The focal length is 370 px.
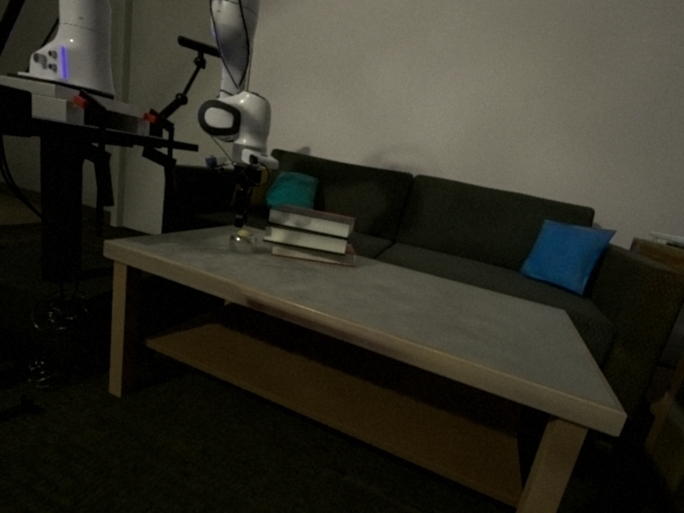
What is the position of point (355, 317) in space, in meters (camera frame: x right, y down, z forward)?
(0.027, 0.121, 0.740)

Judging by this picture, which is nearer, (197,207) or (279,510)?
(279,510)

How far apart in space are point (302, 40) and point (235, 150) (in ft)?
4.905

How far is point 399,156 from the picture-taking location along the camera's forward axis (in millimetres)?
2050

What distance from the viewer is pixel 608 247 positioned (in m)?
1.476

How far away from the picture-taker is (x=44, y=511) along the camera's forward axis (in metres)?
0.701

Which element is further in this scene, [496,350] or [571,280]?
[571,280]

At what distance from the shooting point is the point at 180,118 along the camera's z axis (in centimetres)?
252.9

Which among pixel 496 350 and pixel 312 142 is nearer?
pixel 496 350

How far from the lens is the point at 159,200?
270.1cm

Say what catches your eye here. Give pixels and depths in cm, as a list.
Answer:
- blue cushion (562, 250): 146.5 cm
- red-spined black book (292, 218): 107.5 cm

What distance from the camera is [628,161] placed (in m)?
1.716

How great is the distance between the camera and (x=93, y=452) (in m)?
0.844

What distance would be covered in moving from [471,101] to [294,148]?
3.331ft

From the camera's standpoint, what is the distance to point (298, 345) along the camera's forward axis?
117.6 cm

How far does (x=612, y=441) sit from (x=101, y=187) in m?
1.640

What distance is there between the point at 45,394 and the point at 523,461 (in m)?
1.326

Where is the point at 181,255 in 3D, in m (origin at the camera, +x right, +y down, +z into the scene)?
(-0.399, -0.003, 0.928)
